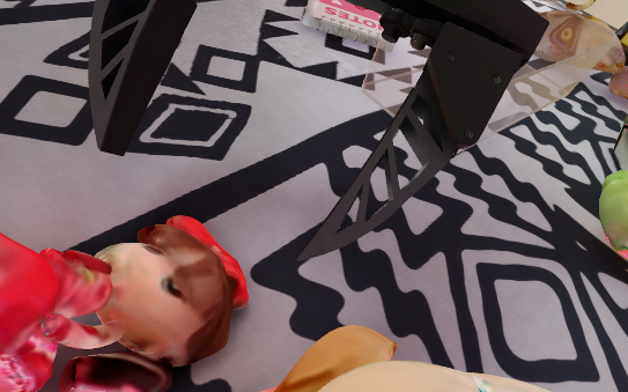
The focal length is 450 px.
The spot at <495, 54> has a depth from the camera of 5.3 inches.
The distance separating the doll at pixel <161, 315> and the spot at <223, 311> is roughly 1.1 inches.
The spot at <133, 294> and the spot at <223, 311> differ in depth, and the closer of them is the spot at <133, 294>.
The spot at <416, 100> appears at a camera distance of 5.9 inches.
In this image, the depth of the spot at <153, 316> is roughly 5.8 inches.
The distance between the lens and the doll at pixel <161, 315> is 5.8 inches.
